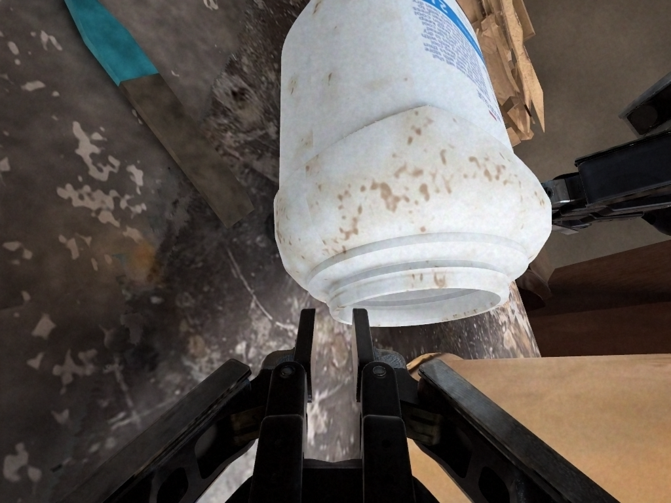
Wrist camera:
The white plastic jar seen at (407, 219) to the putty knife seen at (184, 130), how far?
roughly 117 mm
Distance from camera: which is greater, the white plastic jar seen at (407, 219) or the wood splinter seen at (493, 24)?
the wood splinter
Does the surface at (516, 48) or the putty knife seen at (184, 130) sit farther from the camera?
the surface at (516, 48)
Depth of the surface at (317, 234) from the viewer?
roughly 130 mm
